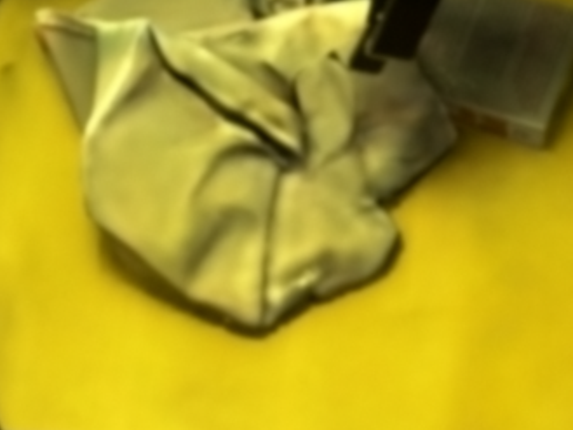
(1) What is the distance between the camera and the grey crumpled cloth at 225,230? [feet] Digits only.
Solution: 4.4
(2) Depth estimate for the point at 570,159, please. [feet] Digits only.
Solution: 4.7
(3) The point at 74,42 — depth? [feet] Digits only.
Solution: 4.6
(4) Report the depth value at the point at 490,366. [feet] Digits only.
Solution: 4.4
(5) How far from the camera would you say the point at 572,79 is? [feet] Digits only.
Solution: 4.8
